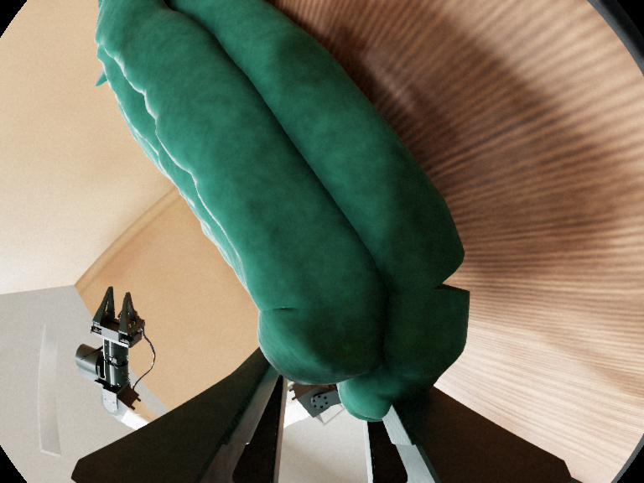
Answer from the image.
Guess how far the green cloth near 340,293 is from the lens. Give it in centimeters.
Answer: 4.0 centimeters
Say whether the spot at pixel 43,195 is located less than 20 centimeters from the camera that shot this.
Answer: nope
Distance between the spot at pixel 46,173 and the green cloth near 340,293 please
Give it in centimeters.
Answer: 68.3 centimeters
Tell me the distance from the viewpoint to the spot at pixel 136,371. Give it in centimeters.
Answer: 82.9 centimeters
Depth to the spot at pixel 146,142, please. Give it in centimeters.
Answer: 8.7 centimeters
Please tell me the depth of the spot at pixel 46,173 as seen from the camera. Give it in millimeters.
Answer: 328 millimeters
